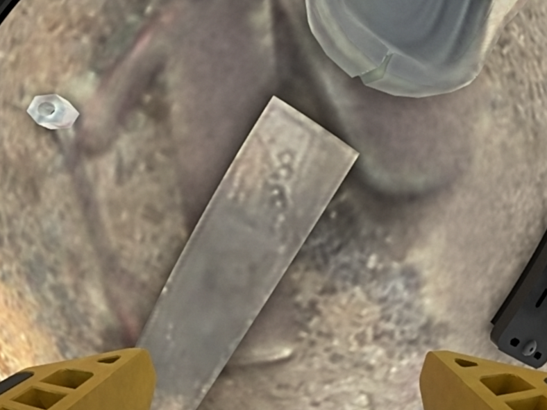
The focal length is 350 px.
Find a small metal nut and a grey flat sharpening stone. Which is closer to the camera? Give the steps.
Small metal nut: pixel (48, 120), depth ≈ 13.9 cm
Grey flat sharpening stone: pixel (234, 235), depth ≈ 16.3 cm
Compare the depths: 13.9 < 16.3
Closer to the camera: small metal nut
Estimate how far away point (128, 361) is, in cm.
8.5
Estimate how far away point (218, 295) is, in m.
0.172
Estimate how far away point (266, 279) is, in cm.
17.1
